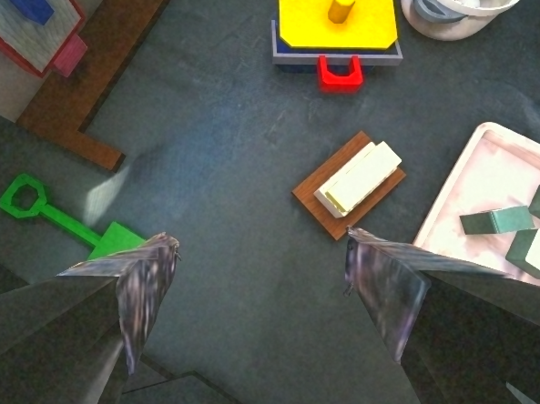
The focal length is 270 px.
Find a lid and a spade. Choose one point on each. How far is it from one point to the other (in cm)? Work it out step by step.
Lid: at (311, 21), depth ≈ 28.6 cm
Spade: at (118, 235), depth ≈ 27.2 cm
Difference in the image plane ≈ 29.5 cm
Depth difference = 28.6 − 27.2 = 1.4 cm
Distance = √(difference in the image plane² + depth difference²) = √(29.5² + 1.4²) = 29.5 cm
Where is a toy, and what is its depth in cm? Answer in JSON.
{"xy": [301, 62], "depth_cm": 28.9}
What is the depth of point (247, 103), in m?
0.317
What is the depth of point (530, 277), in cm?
27.8
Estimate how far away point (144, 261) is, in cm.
5.6
